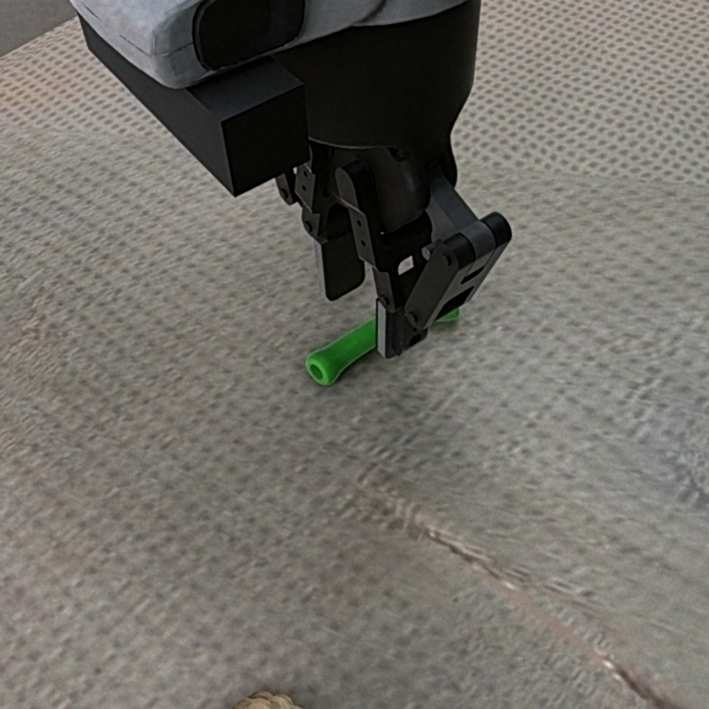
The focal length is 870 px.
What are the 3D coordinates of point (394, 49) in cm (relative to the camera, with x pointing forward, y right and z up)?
(25.0, 1.2, 8.8)

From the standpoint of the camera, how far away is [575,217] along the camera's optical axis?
461mm

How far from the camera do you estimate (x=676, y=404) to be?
0.39 meters

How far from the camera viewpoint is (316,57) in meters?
0.25

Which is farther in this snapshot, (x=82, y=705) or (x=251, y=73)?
(x=82, y=705)

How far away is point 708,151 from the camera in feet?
1.61

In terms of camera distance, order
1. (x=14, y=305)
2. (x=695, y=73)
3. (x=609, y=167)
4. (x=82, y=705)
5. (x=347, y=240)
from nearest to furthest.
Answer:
(x=82, y=705) → (x=347, y=240) → (x=14, y=305) → (x=609, y=167) → (x=695, y=73)

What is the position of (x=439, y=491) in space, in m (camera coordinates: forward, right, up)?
(0.360, 0.035, -0.057)

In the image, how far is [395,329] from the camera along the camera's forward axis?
36.8 cm

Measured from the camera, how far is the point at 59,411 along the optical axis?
1.292 ft

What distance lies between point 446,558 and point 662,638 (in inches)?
3.32

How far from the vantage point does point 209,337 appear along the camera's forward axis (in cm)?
41.8

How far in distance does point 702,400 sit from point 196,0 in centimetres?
28.4

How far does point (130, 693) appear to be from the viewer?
31.6 centimetres

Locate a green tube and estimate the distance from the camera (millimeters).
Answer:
[339, 356], 392 millimeters

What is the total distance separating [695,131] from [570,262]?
0.13m

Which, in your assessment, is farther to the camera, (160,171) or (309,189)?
(160,171)

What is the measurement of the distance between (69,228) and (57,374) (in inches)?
3.93
